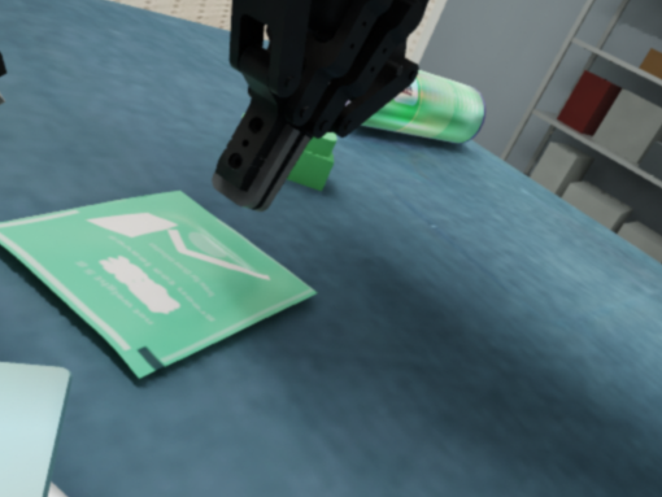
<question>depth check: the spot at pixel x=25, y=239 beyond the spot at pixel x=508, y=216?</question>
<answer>No</answer>
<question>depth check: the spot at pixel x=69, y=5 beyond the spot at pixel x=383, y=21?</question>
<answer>Yes</answer>
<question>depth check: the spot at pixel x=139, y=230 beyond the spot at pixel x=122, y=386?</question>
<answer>Yes</answer>
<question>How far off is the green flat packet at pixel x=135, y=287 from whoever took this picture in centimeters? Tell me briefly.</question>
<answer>Close to 23.0 centimetres.</answer>
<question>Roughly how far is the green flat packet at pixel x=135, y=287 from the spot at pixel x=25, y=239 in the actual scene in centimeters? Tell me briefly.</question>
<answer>Around 4.4 centimetres, point to point.</answer>
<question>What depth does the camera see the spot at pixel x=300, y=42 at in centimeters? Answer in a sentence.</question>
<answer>Its depth is about 20.2 centimetres.</answer>
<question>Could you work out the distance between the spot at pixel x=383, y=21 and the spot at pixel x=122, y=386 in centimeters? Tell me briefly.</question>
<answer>Straight line: 16.5 centimetres.</answer>
